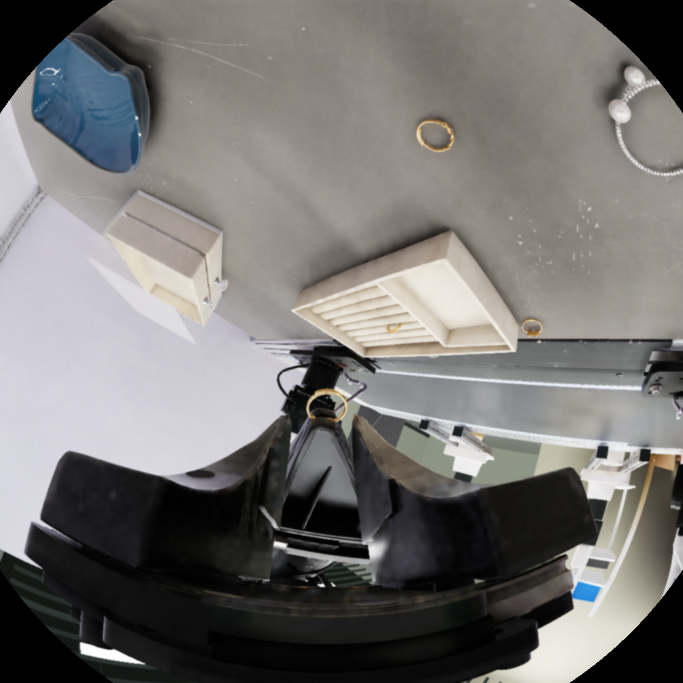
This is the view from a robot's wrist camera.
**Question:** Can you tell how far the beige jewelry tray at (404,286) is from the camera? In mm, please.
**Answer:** 255

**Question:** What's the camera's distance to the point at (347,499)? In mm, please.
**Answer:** 166

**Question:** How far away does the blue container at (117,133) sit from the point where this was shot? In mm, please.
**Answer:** 156

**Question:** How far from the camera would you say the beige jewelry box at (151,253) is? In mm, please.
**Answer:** 250

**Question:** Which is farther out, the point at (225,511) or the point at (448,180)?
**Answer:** point at (448,180)

